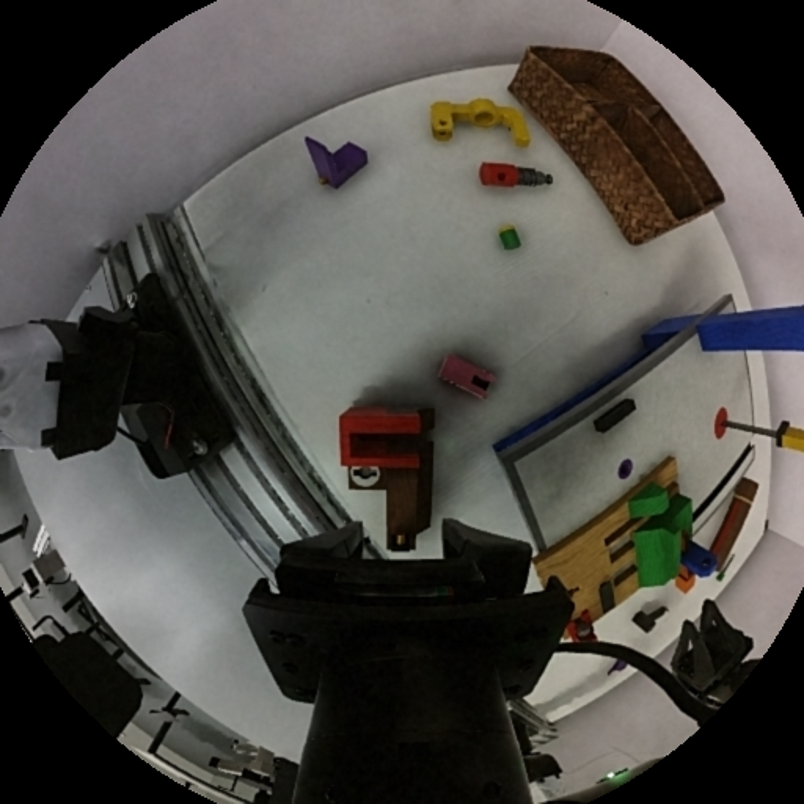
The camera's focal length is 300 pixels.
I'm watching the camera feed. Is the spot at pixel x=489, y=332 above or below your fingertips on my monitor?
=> above
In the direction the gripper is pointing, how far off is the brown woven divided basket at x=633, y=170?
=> about 4.2 centimeters
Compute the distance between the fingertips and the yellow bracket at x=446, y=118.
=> about 36.2 centimeters
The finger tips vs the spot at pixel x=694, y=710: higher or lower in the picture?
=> higher
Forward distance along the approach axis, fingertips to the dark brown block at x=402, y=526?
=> about 5.4 centimeters
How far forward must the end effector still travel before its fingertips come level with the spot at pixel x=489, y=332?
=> about 10.2 centimeters
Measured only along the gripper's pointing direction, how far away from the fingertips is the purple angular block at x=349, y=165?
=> about 8.5 centimeters
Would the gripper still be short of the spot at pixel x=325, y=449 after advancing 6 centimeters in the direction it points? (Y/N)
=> Y
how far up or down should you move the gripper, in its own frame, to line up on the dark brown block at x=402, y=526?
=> down: 3.0 centimeters
